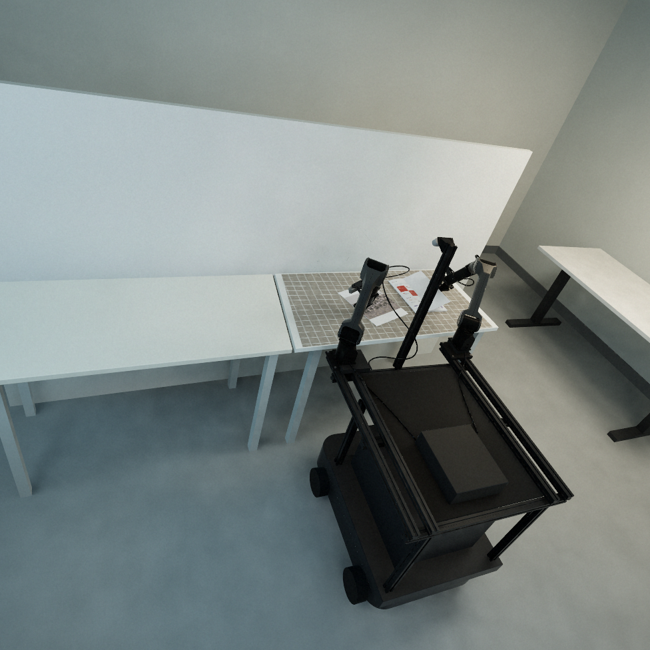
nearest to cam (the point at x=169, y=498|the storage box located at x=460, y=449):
the storage box located at x=460, y=449
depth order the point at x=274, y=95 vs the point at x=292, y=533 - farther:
the point at x=274, y=95
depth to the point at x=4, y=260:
181cm
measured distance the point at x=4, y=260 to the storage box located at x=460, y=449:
189cm
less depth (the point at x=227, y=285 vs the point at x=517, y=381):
the point at x=227, y=285
